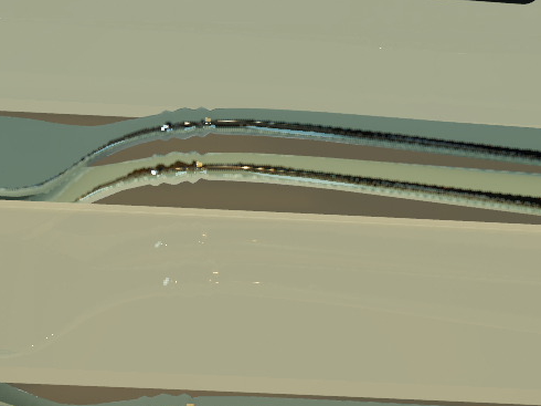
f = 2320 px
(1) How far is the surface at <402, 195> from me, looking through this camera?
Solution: 433 mm
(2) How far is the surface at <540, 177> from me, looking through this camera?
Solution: 441 mm
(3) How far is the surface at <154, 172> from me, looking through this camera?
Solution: 429 mm
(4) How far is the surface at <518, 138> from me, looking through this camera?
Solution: 446 mm
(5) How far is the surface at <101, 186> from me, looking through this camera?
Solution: 429 mm
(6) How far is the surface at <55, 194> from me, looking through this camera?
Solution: 432 mm
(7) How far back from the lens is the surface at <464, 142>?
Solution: 443 mm
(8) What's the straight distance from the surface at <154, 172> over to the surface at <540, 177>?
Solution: 74 mm
